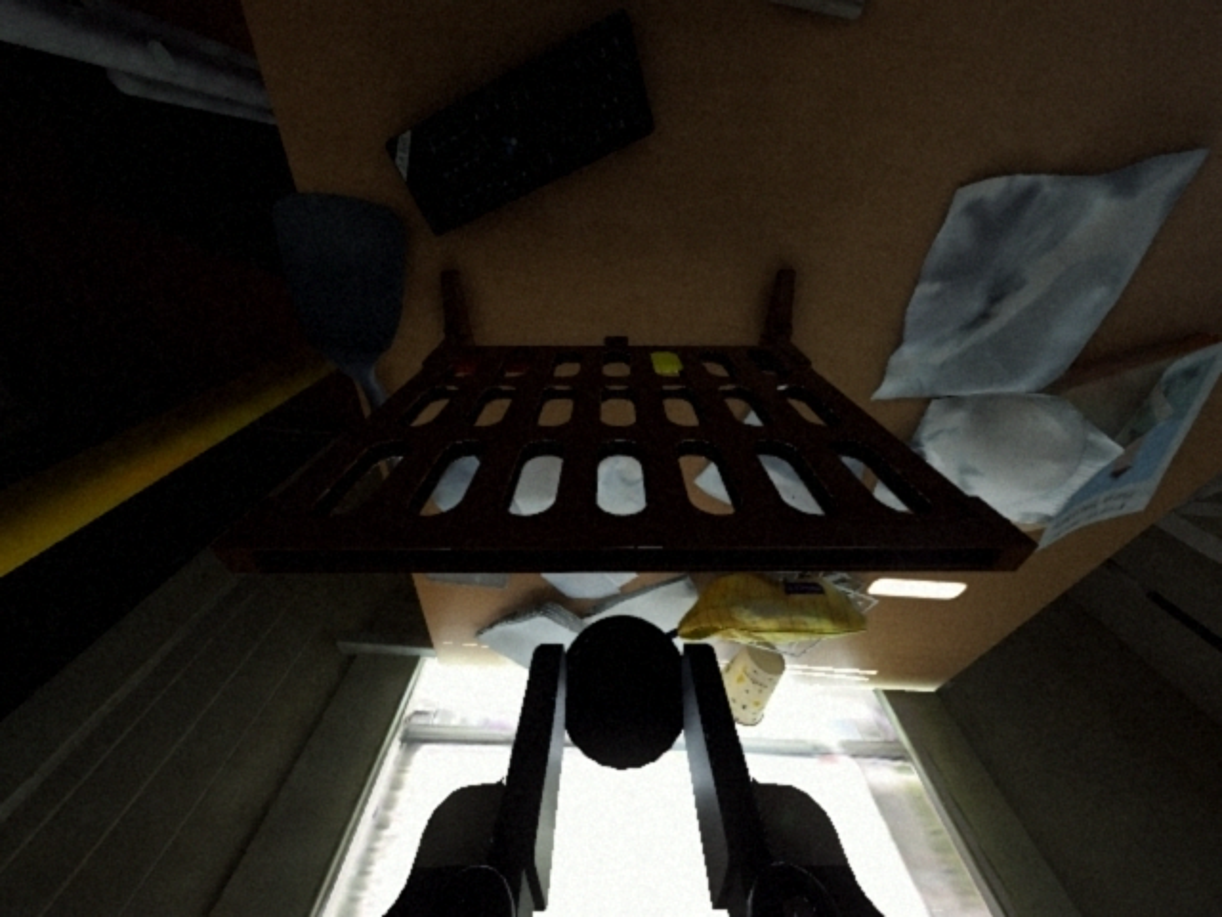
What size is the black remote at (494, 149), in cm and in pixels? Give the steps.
Actual span ≈ 15.8 cm
Edge pixels: (412, 195), (641, 68)
Span in pixels = sqrt((641 - 412)^2 + (195 - 68)^2) = 262 px
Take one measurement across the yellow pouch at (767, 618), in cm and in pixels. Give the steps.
Actual span ≈ 7.7 cm
Edge pixels: (767, 641), (768, 577)
Span in pixels = sqrt((768 - 767)^2 + (641 - 577)^2) = 64 px
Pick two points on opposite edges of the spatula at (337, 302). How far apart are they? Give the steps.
Actual span ≈ 8.4 cm
Edge pixels: (290, 302), (402, 302)
Span in pixels = 402 - 290 = 112 px
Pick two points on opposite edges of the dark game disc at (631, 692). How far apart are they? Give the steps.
Actual span ≈ 2.9 cm
Edge pixels: (565, 692), (683, 692)
Span in pixels = 683 - 565 = 118 px
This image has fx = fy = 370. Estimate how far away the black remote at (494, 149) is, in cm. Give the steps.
Distance from the camera = focal length * actual span / span in pixels = 370 * 15.8 / 262 = 22.3 cm
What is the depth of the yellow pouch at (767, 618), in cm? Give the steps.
Distance from the camera = focal length * actual span / span in pixels = 370 * 7.7 / 64 = 44.5 cm
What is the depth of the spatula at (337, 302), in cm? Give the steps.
Distance from the camera = focal length * actual span / span in pixels = 370 * 8.4 / 112 = 27.8 cm
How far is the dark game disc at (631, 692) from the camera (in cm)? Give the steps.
Distance from the camera = focal length * actual span / span in pixels = 370 * 2.9 / 118 = 9.1 cm
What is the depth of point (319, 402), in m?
1.177
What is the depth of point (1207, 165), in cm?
25.8
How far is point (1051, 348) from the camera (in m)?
0.308
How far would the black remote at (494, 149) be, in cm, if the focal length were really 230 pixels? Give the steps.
Distance from the camera = focal length * actual span / span in pixels = 230 * 15.8 / 262 = 13.9 cm
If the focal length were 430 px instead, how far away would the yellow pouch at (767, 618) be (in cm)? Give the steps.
Distance from the camera = focal length * actual span / span in pixels = 430 * 7.7 / 64 = 51.7 cm
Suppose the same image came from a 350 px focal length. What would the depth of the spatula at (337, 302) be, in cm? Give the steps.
Distance from the camera = focal length * actual span / span in pixels = 350 * 8.4 / 112 = 26.2 cm
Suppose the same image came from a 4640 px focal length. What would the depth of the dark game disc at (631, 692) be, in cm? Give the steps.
Distance from the camera = focal length * actual span / span in pixels = 4640 * 2.9 / 118 = 114.0 cm
